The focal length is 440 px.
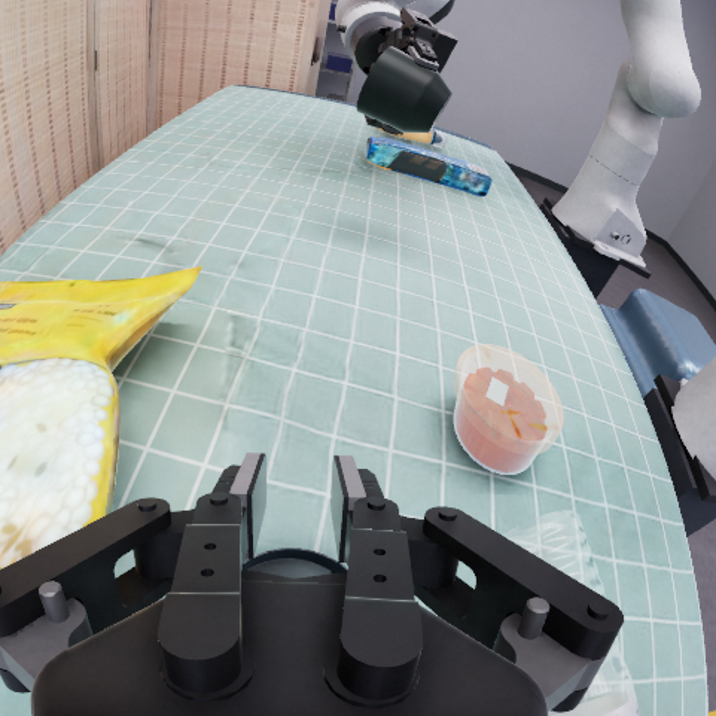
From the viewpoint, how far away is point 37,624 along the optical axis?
5.7 centimetres

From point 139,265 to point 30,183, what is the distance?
37.2 cm

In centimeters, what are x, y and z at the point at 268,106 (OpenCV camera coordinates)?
(-17.3, -55.6, 84.4)

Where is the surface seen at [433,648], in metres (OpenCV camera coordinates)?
(0.014, 0.047, 0.061)

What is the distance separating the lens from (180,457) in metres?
0.24

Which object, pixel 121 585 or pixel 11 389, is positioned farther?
pixel 11 389

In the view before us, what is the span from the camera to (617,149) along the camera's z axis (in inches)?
24.64

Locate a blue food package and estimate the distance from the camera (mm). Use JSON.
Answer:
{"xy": [386, 152], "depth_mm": 651}

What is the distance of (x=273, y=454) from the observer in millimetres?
264

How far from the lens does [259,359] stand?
12.46 inches

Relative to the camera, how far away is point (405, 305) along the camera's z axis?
0.41m

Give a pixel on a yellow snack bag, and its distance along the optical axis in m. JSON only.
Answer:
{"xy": [8, 469], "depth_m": 0.165}

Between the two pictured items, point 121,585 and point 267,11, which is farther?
point 267,11

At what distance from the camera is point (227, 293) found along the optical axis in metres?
0.36

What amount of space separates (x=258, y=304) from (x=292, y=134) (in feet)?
1.65

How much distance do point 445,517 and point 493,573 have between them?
0.073 feet

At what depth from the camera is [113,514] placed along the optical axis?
0.09m

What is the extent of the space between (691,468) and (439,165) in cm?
55.5

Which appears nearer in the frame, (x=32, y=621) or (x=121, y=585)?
(x=32, y=621)
